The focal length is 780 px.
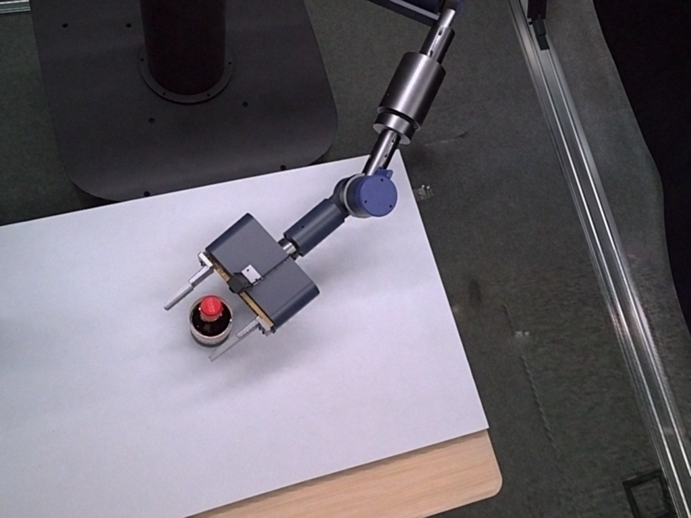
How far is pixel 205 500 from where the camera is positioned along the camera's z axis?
113.7 centimetres

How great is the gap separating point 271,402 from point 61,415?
306 millimetres

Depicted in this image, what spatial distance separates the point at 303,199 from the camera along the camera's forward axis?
130.9 centimetres

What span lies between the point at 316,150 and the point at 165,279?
53.3 cm

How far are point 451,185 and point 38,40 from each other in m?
1.086

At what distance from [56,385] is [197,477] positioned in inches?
9.77

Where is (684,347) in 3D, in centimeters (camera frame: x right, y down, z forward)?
(90.7, 23.7, 209.1)

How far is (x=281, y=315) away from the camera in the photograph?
1107mm

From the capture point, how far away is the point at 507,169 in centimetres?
217.0

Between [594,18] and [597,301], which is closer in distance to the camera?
[597,301]

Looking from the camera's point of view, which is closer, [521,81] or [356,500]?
[356,500]

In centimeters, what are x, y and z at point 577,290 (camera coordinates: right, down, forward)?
(62.2, 8.4, 209.1)

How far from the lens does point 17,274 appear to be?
3.914ft

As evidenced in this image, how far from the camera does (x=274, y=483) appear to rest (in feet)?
3.807

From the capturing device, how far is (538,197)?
7.084 ft

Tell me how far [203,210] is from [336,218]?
0.247 m

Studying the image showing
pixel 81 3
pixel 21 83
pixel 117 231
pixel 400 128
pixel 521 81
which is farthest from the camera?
pixel 521 81

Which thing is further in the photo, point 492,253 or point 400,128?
point 492,253

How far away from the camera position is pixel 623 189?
2.212 metres

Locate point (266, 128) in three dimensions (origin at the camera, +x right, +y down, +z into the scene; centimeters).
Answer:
(-16.6, -27.3, 163.2)

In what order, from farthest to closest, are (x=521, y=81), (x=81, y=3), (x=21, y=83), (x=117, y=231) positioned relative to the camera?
(x=521, y=81) → (x=21, y=83) → (x=81, y=3) → (x=117, y=231)

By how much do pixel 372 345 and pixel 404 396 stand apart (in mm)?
95

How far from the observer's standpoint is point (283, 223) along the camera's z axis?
4.231ft
